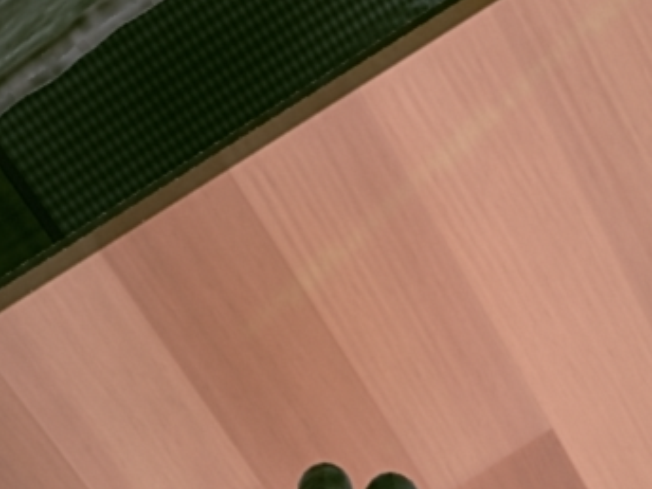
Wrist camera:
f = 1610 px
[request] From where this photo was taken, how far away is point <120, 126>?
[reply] The depth is 790 mm.
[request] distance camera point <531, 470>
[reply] It's about 525 mm away.
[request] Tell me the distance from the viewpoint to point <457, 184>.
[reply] Point <457, 184> sits about 482 mm away.
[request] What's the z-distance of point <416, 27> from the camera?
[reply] I'd estimate 490 mm.
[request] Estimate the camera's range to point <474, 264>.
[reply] It's 493 mm away.
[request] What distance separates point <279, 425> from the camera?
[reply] Close to 497 mm.
